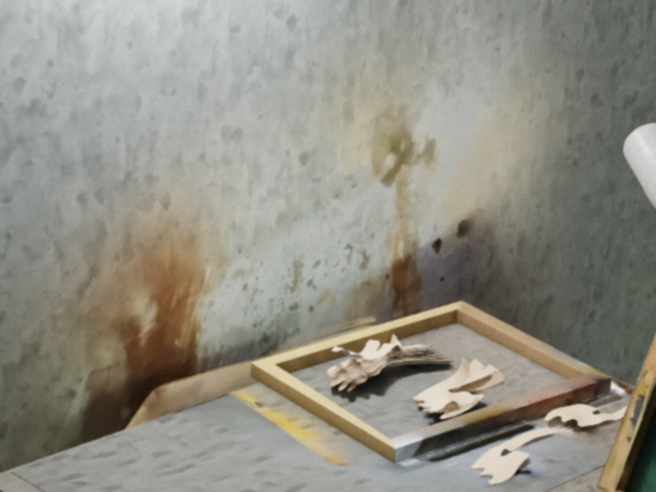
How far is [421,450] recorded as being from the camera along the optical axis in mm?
3852

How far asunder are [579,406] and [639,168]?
424 millimetres

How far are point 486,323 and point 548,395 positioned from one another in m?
0.316

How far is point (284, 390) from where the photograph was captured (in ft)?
13.224

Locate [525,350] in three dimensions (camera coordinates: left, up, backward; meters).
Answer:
(-0.354, -0.187, -4.240)

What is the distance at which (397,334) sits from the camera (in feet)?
14.051

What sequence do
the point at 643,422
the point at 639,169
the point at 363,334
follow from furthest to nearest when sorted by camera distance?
the point at 363,334 → the point at 639,169 → the point at 643,422

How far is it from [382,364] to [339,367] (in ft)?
0.246

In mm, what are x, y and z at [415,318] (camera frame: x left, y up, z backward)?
(-160, -132, -4319)

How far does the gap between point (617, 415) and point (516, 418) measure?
18.3cm

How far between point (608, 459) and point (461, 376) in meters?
0.461

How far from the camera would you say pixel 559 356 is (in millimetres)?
4190

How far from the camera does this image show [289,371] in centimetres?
412.7

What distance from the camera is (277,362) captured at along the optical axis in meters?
4.104

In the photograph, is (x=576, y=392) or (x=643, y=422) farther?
(x=576, y=392)

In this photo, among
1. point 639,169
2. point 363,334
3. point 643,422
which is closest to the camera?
point 643,422

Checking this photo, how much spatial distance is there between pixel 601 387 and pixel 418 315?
1.320ft

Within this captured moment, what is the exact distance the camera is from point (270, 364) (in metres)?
4.094

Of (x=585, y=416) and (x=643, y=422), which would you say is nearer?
(x=643, y=422)

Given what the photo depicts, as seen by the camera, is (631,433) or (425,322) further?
(425,322)

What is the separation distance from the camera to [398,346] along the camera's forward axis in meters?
4.151

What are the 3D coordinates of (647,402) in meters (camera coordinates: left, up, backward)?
(-0.498, -0.244, -3.681)

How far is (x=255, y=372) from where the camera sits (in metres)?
4.092
